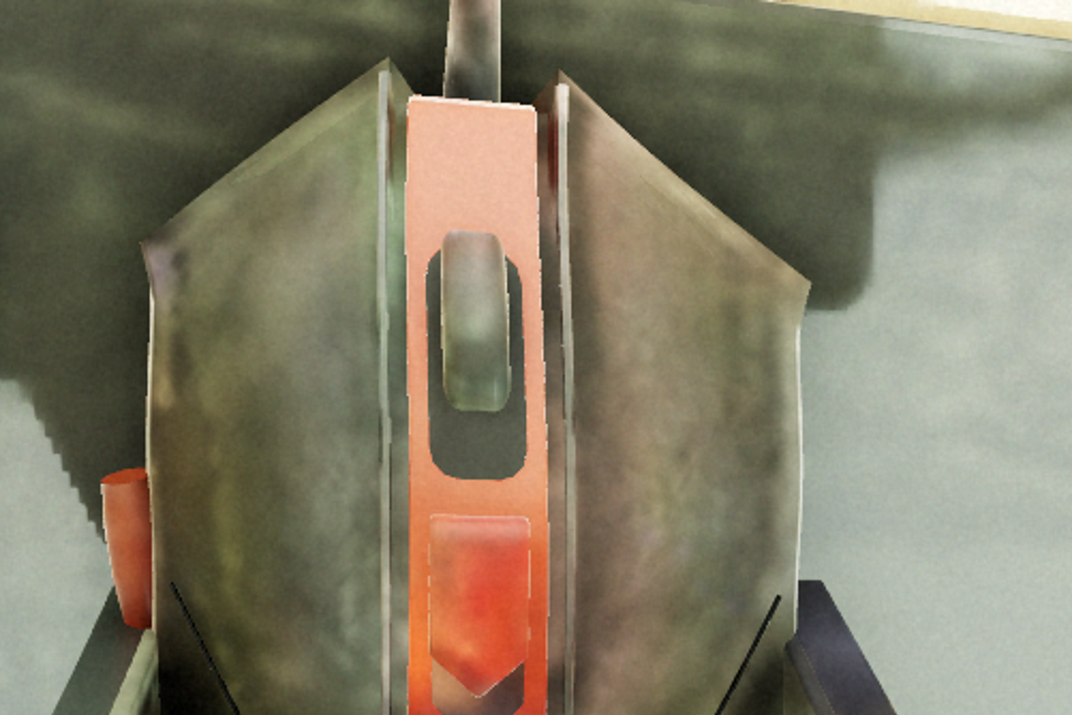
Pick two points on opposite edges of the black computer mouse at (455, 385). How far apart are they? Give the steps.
Real span ≈ 6.2 cm
Edges: (147, 385), (800, 385)
Span in pixels = 800 - 147 = 653 px
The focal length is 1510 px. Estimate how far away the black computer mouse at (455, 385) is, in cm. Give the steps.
Distance from the camera = focal length × real span / span in pixels = 1510 × 6.2 / 653 = 14.3 cm
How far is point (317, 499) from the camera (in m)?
0.134
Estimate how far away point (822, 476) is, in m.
0.176
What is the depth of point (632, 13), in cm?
16.1
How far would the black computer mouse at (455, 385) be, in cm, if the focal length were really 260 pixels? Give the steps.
Distance from the camera = focal length × real span / span in pixels = 260 × 6.2 / 653 = 2.5 cm
